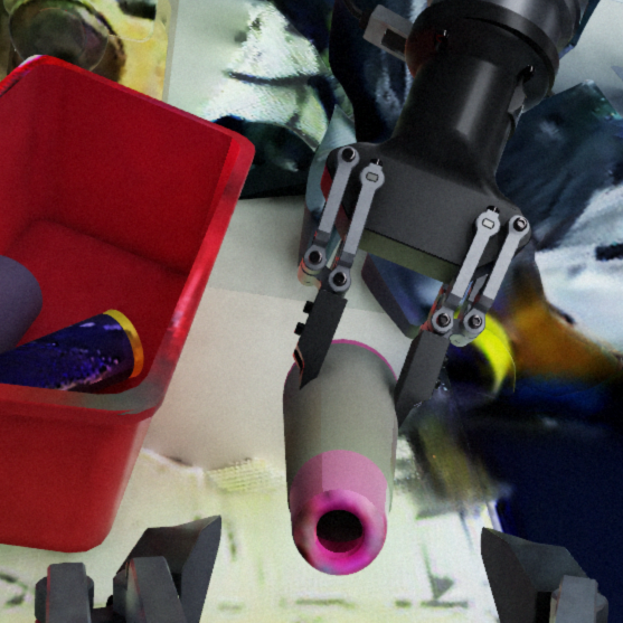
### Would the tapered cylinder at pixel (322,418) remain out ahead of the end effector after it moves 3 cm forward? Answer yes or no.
yes

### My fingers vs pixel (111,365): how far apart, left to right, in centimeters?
Maybe 16.4 cm to the left.

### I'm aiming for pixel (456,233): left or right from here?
That's right.

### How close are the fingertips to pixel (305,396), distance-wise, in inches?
approx 4.3 in

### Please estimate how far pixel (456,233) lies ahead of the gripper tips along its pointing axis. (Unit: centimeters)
Pixel (456,233) is 14.8 cm ahead.

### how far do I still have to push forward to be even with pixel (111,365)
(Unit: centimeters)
That'd be 40.2 cm.

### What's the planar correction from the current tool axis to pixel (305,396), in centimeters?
Go 1.5 cm to the left and 1.7 cm up.

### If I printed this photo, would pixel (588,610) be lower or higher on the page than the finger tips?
Pixel (588,610) is lower in the photo.

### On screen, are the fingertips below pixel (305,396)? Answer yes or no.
Yes.

